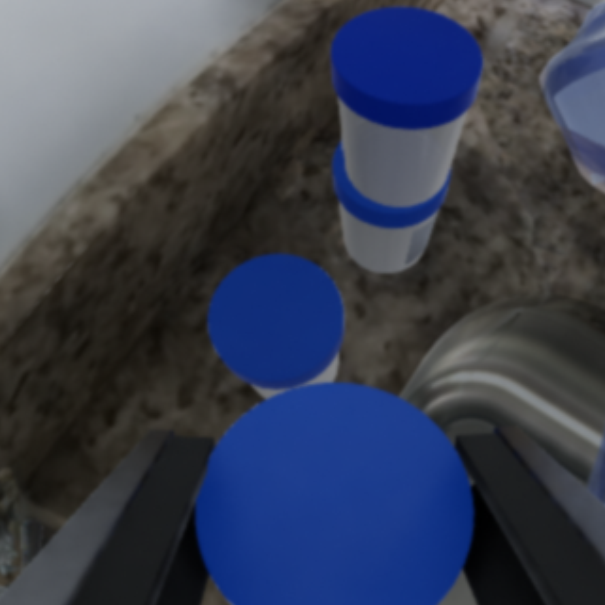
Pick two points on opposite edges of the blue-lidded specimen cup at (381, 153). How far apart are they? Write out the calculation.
Real span: about 3.7 cm
Endpoints: (343, 149), (452, 161)
Apparent span = sqrt((452 - 343)^2 + (161 - 149)^2) = 110 px
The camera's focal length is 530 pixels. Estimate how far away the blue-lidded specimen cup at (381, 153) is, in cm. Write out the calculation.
Depth = focal length * real span / apparent span = 530 * 3.7 / 110 = 17.8 cm
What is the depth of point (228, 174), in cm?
22.6
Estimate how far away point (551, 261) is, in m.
0.237
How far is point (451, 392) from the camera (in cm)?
36.5
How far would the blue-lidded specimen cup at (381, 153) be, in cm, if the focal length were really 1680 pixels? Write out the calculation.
Depth = focal length * real span / apparent span = 1680 * 3.7 / 110 = 56.5 cm
